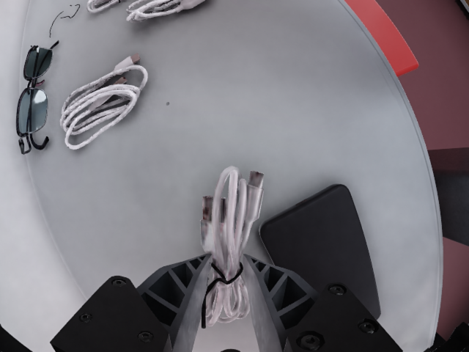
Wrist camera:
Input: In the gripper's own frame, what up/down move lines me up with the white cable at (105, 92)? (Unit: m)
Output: 0.107 m up
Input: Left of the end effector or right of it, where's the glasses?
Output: left
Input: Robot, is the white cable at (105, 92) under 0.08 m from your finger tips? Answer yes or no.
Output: no
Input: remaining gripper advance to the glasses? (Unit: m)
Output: 0.031 m
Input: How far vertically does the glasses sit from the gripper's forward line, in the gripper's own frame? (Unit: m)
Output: 0.116 m up
